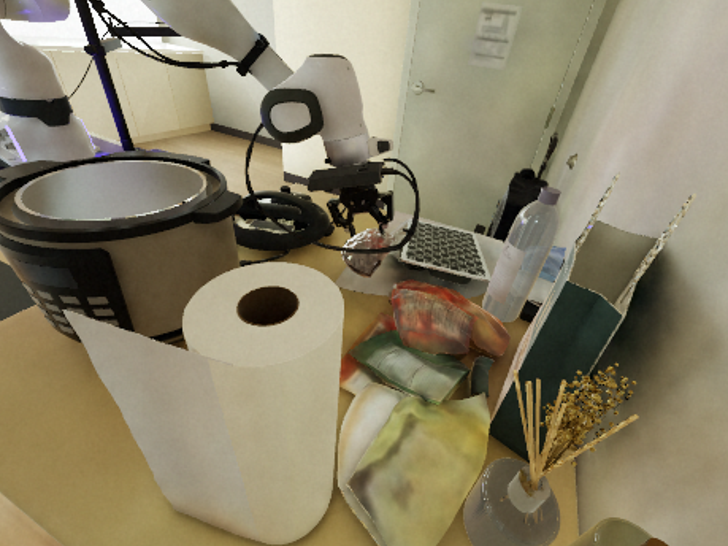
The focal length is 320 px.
Seen from the camera, the spot at [62, 199] lies at a depth of 52 cm.
When the white paper towel roll at [240, 427] and the reed diffuser at [494, 524] are compared by camera distance, the farther is the reed diffuser.
The camera sees the yellow packet at [422, 453] at a depth of 38 cm.
The image puts the spot at [284, 378] at a depth of 20 cm.
The camera sees the green packet at [414, 373] at a depth of 48 cm.
Of the spot at [724, 427] and the spot at [525, 316], the more distant from the viewpoint is the spot at [525, 316].
